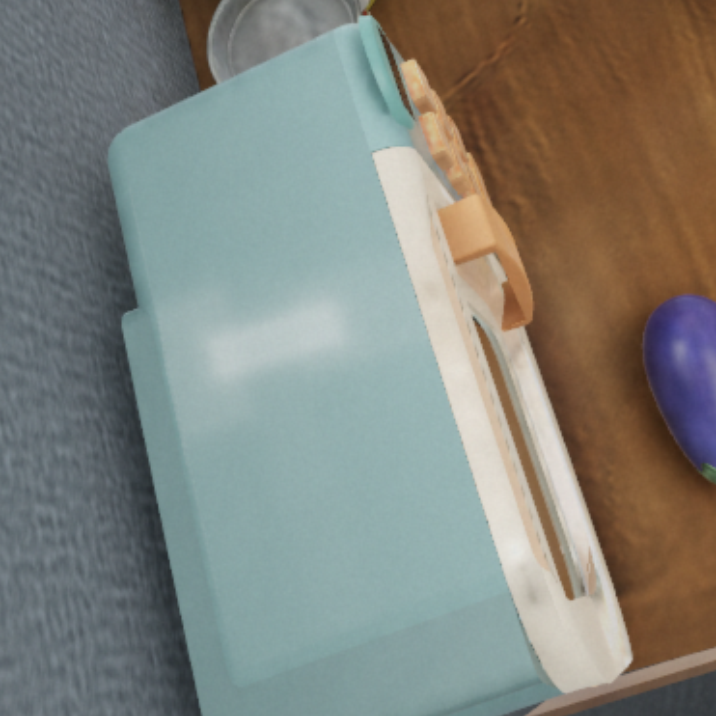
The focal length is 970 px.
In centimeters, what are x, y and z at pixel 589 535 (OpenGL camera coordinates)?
(8.5, -6.4, -35.5)

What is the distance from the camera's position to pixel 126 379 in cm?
34.3

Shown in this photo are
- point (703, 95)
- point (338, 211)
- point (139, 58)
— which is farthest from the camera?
point (139, 58)

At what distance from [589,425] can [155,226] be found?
190 millimetres

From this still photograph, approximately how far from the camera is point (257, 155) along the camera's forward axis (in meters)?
0.303

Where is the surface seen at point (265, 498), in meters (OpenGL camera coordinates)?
(-0.025, -0.039, -0.282)

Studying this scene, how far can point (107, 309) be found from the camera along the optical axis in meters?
0.347

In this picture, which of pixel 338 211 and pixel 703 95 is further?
pixel 703 95

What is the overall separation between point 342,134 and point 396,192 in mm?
26

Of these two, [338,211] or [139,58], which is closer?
[338,211]

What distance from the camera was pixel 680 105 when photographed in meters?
0.404

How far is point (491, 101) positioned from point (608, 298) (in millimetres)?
109

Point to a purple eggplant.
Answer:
(697, 396)

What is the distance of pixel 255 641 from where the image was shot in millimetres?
276

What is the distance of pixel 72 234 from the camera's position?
344 mm

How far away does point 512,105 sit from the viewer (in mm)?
431

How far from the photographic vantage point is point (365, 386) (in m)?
0.277

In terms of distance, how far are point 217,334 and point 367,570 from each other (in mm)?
83
